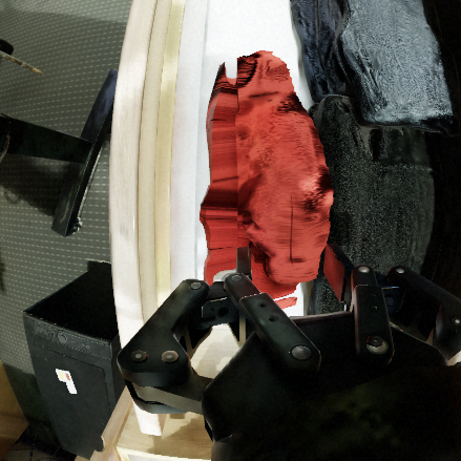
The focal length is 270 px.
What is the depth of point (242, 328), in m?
0.102
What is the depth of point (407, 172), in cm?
24.2
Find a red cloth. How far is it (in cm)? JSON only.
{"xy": [266, 159], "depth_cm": 24.5}
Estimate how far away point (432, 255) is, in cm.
24.8
